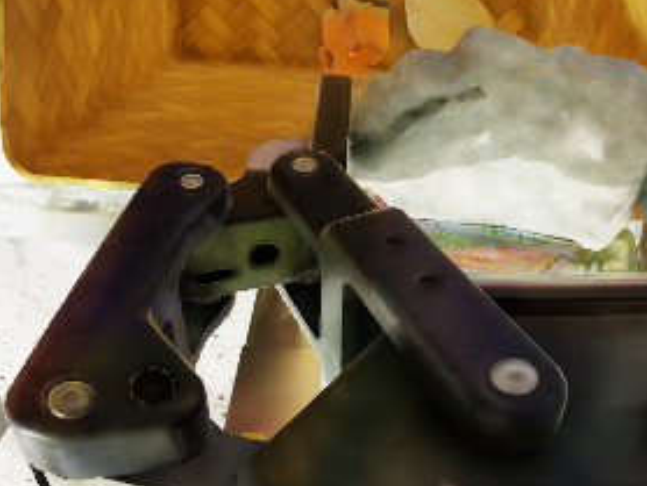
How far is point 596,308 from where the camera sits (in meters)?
0.092

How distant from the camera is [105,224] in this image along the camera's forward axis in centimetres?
134.0

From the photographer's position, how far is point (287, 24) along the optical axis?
0.557 meters

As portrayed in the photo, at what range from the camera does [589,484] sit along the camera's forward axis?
0.232 feet

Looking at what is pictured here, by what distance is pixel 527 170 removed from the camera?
0.483ft

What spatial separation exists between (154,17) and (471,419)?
1.547 feet

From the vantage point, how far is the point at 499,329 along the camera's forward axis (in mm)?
80

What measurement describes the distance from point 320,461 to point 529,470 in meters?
0.022

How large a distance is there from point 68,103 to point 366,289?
0.282 meters

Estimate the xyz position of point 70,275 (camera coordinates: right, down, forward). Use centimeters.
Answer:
(-53.8, 8.1, 146.8)

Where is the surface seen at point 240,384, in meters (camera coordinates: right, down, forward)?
(-0.104, 0.181, 0.892)

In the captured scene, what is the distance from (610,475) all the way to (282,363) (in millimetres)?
888

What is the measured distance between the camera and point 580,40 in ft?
1.474

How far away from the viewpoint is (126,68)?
42.8 cm

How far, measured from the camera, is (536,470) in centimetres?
7.3

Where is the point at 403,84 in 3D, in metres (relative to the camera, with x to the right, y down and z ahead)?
(0.014, -0.028, 0.125)
